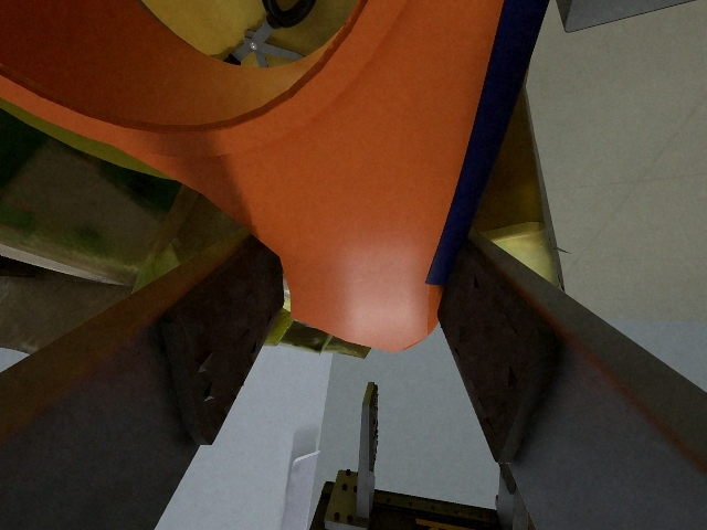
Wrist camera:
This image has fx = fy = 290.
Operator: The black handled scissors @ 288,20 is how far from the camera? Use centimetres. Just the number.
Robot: 18.9
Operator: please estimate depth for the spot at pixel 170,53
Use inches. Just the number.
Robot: 2.7
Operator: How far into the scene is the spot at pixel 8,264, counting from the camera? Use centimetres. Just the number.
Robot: 33.3
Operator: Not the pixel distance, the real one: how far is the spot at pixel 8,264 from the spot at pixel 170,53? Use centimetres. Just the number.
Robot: 44.7
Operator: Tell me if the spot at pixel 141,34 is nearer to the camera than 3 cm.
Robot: no
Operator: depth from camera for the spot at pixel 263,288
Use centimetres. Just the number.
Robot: 6.4
